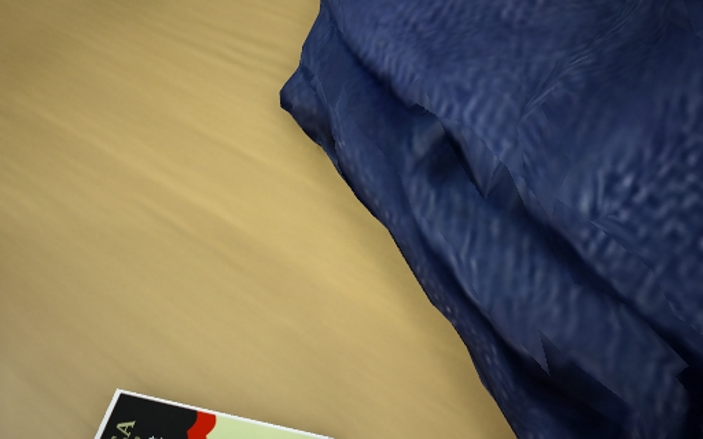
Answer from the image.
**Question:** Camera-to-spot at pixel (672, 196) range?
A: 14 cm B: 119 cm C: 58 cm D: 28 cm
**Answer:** A

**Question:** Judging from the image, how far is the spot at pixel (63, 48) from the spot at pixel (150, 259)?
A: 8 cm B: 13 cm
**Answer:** B

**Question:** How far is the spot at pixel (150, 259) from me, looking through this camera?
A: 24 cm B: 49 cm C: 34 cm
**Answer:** A

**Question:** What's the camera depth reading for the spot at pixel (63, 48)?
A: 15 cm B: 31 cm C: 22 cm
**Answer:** B

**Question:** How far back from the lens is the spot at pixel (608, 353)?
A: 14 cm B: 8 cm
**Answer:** A

